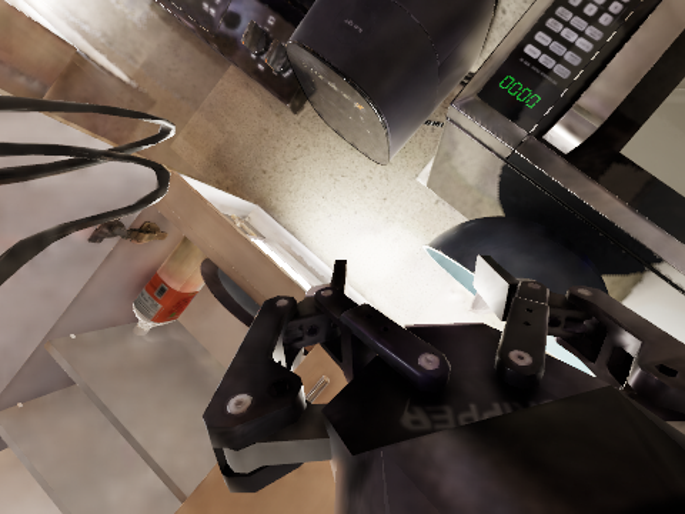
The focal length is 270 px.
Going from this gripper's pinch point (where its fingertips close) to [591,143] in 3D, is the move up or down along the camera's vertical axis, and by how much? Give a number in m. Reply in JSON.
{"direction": "up", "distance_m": 0.123}

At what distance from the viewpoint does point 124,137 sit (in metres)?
0.876

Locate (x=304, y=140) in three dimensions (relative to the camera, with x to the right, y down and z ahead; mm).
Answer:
(-90, -318, 739)

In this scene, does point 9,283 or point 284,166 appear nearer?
point 9,283

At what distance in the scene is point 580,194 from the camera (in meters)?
0.255

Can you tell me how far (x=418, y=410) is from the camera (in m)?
0.065

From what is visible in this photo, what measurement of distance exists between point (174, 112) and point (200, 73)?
0.134 metres

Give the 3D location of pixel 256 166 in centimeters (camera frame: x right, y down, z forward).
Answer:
(-22.6, -25.4, 77.0)

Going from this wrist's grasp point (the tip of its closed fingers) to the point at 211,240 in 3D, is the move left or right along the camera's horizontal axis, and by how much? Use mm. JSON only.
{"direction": "left", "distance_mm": 255}

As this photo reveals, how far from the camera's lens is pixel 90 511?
0.546 meters

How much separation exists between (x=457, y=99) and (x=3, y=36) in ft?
4.017

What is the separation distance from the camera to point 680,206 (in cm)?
22.9

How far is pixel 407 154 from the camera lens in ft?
2.199

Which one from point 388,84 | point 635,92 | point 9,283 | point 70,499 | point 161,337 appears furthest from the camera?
point 161,337

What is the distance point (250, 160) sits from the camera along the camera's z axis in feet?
2.543

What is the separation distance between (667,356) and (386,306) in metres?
0.611

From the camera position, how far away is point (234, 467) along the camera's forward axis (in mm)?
71

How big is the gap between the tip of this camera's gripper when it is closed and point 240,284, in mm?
354

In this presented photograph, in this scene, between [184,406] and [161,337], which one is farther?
[161,337]

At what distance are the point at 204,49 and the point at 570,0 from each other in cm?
90.7

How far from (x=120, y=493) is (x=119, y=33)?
1217 millimetres

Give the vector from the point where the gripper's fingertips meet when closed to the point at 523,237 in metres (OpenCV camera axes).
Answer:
(0.183, -0.030, 0.140)

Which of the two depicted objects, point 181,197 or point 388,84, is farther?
point 181,197

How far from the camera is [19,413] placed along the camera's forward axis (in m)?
0.607

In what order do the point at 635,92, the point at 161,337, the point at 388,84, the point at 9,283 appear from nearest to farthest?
the point at 635,92 → the point at 388,84 → the point at 9,283 → the point at 161,337

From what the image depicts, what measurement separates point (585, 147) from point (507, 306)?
0.838 feet

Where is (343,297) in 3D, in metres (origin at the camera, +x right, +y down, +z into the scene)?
(0.002, 0.017, 0.114)
